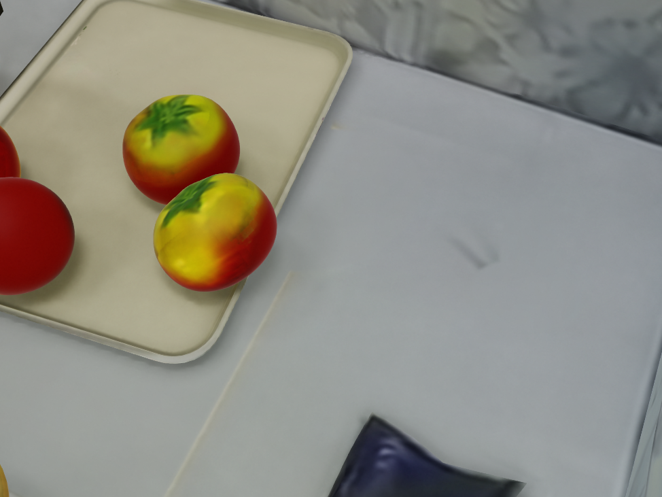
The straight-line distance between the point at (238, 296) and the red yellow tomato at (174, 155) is 0.092 m.
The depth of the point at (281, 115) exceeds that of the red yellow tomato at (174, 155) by 0.102 m.
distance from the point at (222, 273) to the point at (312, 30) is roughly 0.259 m
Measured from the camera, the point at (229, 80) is 0.614 m away.
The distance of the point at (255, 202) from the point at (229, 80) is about 0.182 m.
